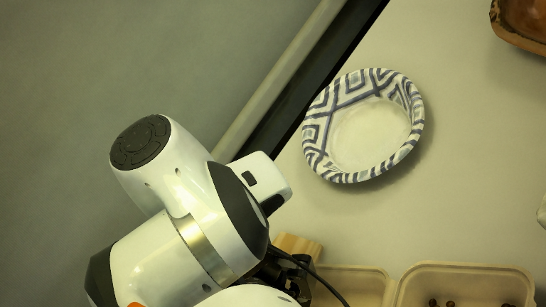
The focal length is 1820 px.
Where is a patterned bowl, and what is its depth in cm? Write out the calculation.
Position in the image: (358, 142)
Opposite edges: (304, 153), (420, 95)
Size in the image = √((420 - 304)² + (153 - 95)²) = 130 px
Actual size ≈ 14.8 cm
Depth = focal length × actual size / size in the image = 1820 × 14.8 / 130 = 207.2 cm
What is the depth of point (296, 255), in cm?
191.5
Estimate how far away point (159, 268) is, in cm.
169.7
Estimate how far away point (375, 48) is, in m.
2.170
